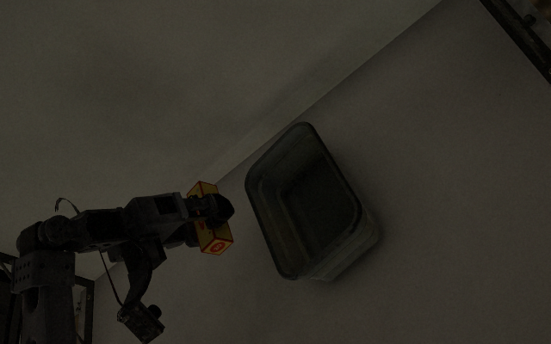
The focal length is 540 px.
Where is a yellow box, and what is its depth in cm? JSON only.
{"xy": [224, 240], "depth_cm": 57.7}
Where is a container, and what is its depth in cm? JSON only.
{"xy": [287, 201], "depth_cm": 65.7}
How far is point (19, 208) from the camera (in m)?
0.75
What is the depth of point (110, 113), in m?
0.65
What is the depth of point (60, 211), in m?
0.77
